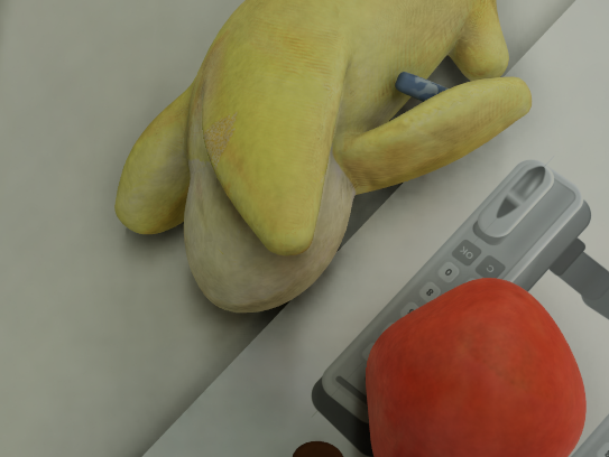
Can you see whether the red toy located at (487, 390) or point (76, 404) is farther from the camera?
Point (76, 404).

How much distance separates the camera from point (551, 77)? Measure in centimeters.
24.5cm.

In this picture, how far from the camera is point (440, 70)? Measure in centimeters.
25.6cm.

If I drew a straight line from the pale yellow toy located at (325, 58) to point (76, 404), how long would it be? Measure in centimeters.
12.4cm.

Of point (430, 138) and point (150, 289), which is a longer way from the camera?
Point (150, 289).

